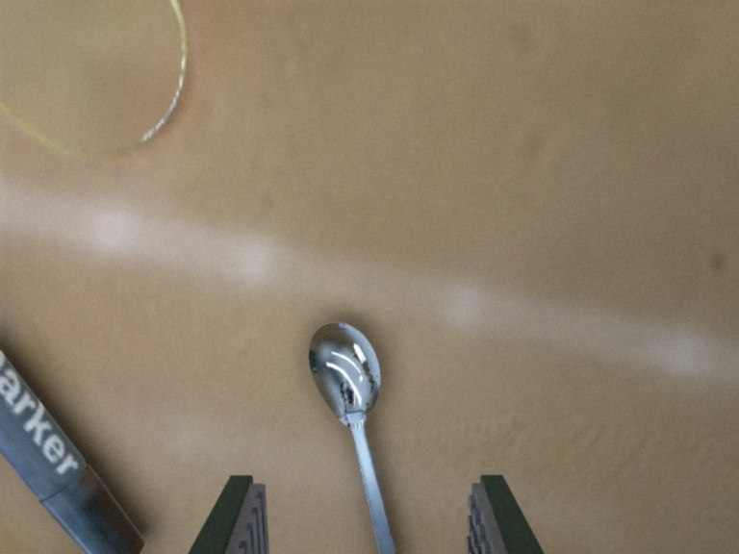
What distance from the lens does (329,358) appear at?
0.183m

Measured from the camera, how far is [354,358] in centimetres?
18.4

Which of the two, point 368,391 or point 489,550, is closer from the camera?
point 489,550

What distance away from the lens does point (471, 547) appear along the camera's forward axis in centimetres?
9.8

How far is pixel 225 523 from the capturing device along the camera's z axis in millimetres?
86

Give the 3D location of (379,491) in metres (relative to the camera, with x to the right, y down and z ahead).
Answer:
(0.004, 0.089, 0.193)

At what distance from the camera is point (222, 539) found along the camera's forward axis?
83 millimetres

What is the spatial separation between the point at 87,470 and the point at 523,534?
0.595ft

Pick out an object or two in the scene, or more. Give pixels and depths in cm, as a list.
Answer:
- spoon (348, 376): 18.7 cm

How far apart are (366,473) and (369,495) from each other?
11mm

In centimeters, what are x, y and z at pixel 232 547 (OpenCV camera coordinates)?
(-2.4, 4.7, 8.2)

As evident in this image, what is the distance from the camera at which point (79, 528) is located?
0.606 feet

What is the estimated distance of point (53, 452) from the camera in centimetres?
18.2

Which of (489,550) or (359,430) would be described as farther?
(359,430)

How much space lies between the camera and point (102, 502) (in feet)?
0.625
